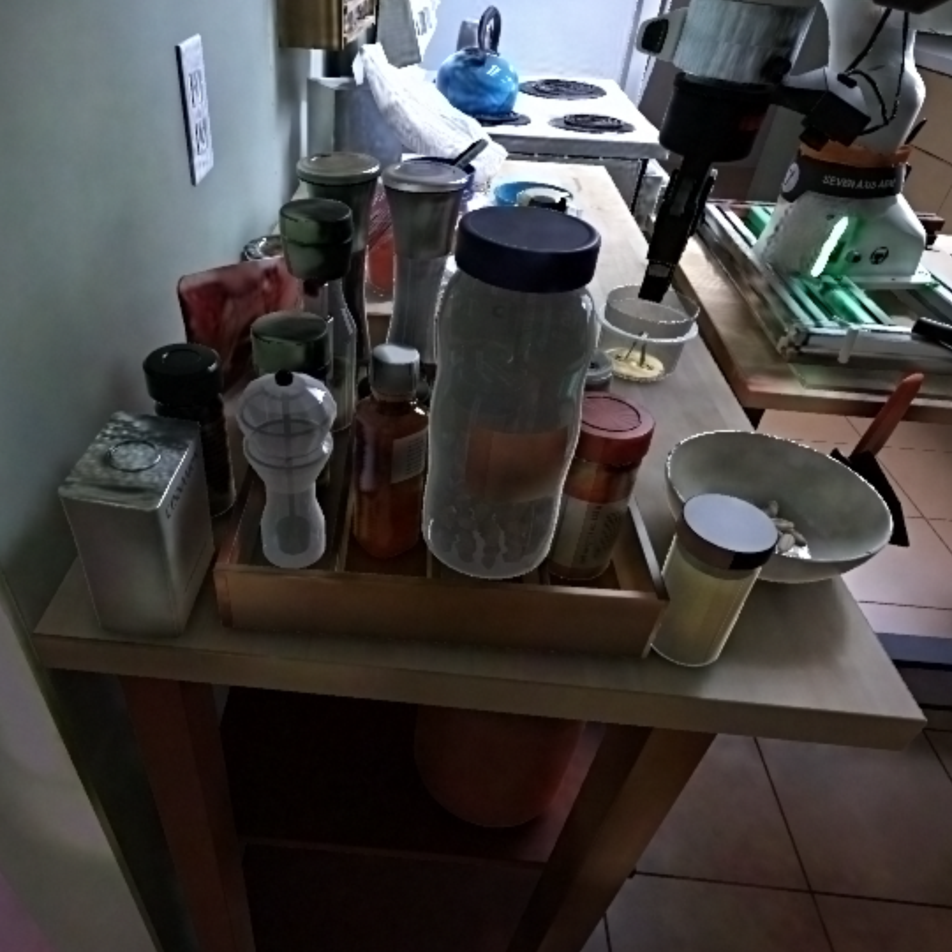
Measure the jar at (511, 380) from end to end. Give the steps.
Physical span: about 19.5 cm
Opposite edges: (496, 578), (526, 206)
Span in pixels = sqrt((526 - 496)^2 + (578 - 206)^2) = 373 px
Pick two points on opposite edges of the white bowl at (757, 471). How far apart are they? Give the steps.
Physical span: about 14.6 cm
Opposite edges: (684, 439), (862, 564)
Span in pixels = sqrt((862 - 684)^2 + (564 - 439)^2) = 218 px
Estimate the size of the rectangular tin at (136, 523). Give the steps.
Physical span: about 13.7 cm
Opposite edges: (123, 410), (150, 636)
Span in pixels = sqrt((150 - 123)^2 + (636 - 410)^2) = 228 px
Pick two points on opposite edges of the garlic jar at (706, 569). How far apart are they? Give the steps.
Physical span: about 10.5 cm
Opposite edges: (663, 657), (742, 500)
Span in pixels = sqrt((742 - 663)^2 + (657 - 500)^2) = 176 px
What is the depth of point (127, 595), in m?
0.41
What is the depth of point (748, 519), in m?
0.39
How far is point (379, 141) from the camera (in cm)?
117.0
